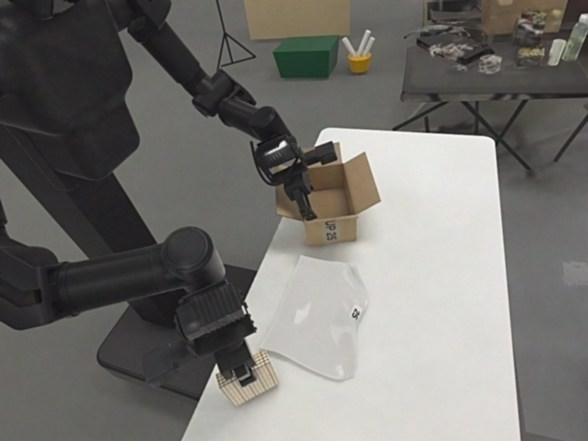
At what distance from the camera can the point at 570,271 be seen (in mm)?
1674

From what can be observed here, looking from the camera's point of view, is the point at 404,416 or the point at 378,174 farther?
the point at 378,174

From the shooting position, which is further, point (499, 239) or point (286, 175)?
point (499, 239)

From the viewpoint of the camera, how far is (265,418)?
70.5 cm

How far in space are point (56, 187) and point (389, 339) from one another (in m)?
0.873

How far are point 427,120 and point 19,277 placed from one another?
2022 mm

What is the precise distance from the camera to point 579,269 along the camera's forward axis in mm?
1678

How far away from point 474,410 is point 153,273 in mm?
622

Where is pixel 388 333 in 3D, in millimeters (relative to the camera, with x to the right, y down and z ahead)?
(207, 249, 789)

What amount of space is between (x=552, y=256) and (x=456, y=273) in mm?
1225

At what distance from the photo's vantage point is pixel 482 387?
0.692m

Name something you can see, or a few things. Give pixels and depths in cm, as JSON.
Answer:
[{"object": "translucent plastic packaging", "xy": [305, 313], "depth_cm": 84.5}]

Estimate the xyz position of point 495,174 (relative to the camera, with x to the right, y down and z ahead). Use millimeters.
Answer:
(607, -140, 1087)

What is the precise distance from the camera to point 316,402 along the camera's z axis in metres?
0.713

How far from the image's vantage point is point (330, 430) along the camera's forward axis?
0.676 metres

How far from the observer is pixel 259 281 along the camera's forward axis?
0.931 m

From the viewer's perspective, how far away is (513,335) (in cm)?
150.9
